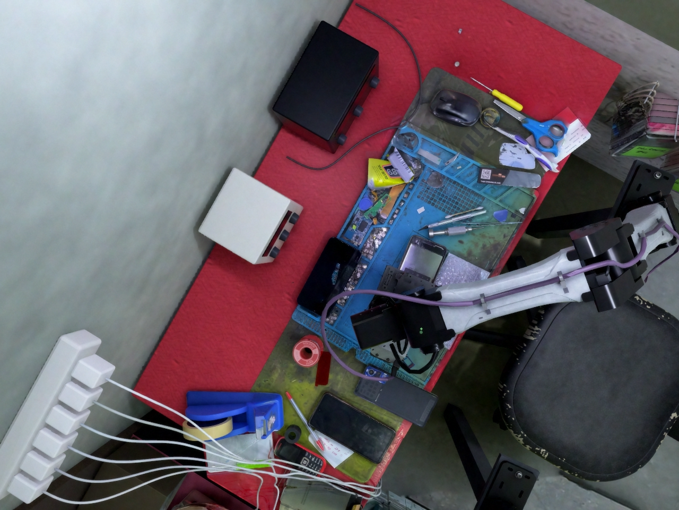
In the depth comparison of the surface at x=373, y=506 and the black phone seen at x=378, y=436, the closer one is the black phone seen at x=378, y=436.
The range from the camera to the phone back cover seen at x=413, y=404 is 40 in.
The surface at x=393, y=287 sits 35 in from the camera.
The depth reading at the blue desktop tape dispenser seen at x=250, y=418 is 39 in.
